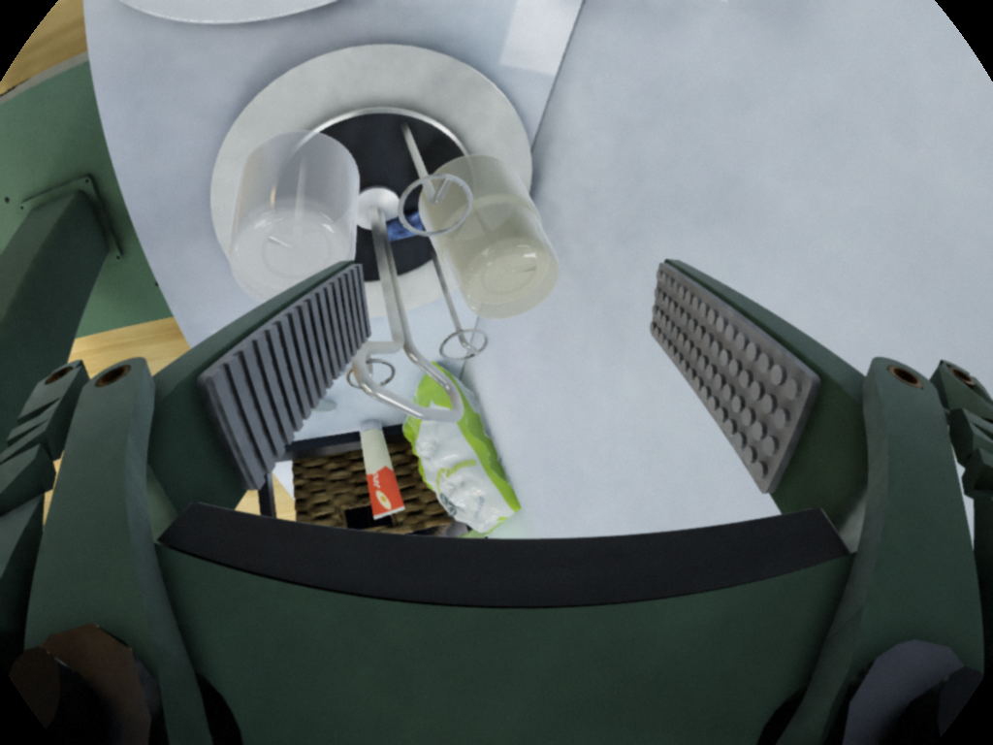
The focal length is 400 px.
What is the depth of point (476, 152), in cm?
29.6
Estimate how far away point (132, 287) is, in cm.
52.1
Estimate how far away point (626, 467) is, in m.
0.273
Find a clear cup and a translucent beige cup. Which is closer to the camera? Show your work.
Clear cup: at (274, 205), depth: about 14.9 cm
Translucent beige cup: at (489, 246), depth: about 22.4 cm
Compare the depths: 14.9 < 22.4
Closer to the camera: clear cup
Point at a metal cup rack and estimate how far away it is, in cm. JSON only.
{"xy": [396, 184], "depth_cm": 29.0}
